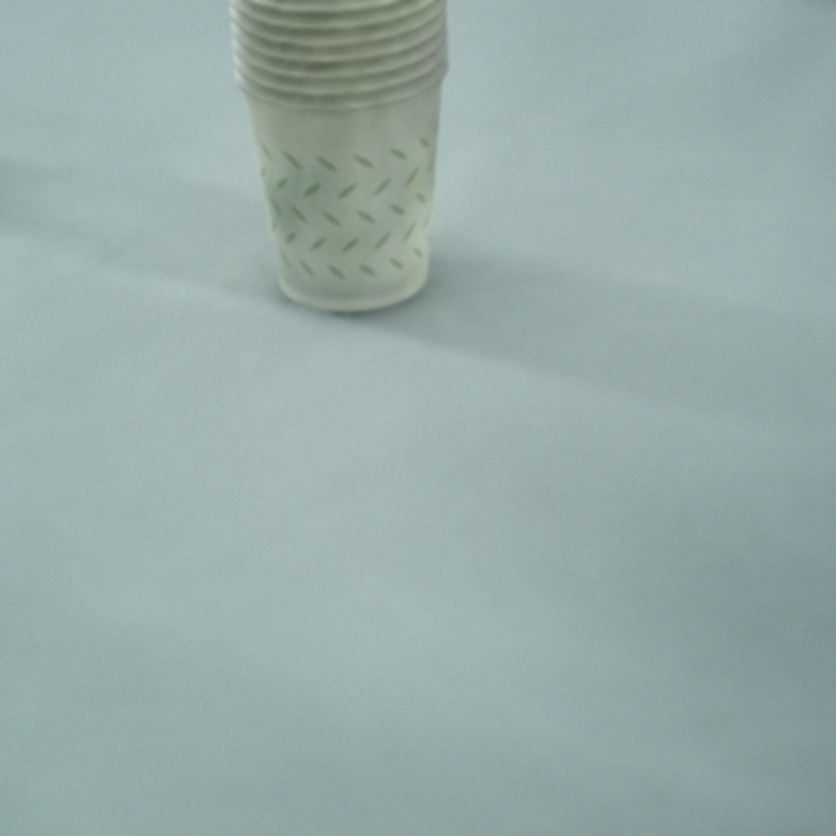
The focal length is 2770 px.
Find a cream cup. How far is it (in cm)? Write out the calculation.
Position in the image: (312, 63)
Endpoints: (255, 156), (436, 156)
Size in pixels = 436 - 255 = 181 px
True size ≈ 6.4 cm
Distance from the camera = focal length · true size / size in pixels = 2770 · 6.4 / 181 = 97.9 cm
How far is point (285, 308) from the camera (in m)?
1.003
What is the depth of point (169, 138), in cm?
114.8
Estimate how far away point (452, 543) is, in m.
0.854
